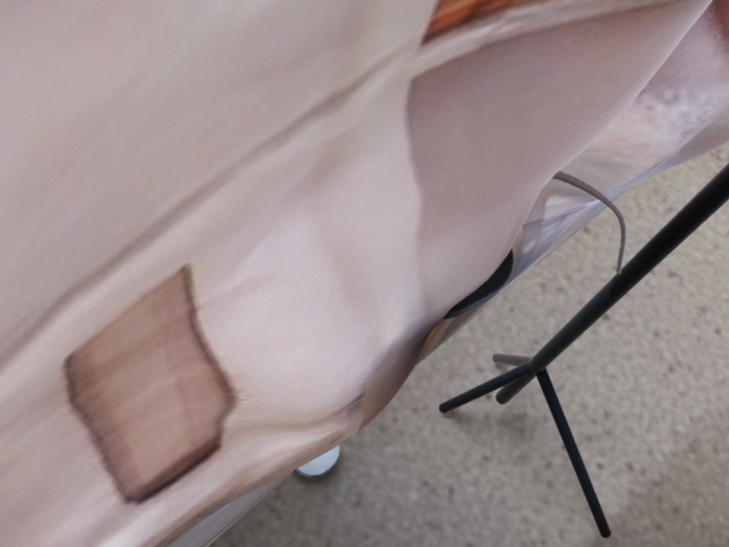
The surface at [264, 429] or the surface at [114, 105], which one's closer?
Answer: surface at [114, 105]
In terms of depth, which comes first from the camera: the surface at [266, 505] or the surface at [337, 428]?
Answer: surface at [337, 428]
Along the viewing direction, how far away is the surface at [524, 482], in metres?
Answer: 1.37
The surface at [597, 280] is how far from the camera, in metres?
Answer: 1.51
Where along the depth axis is the surface at [579, 402], counting from the camera, in metres?
Answer: 1.43
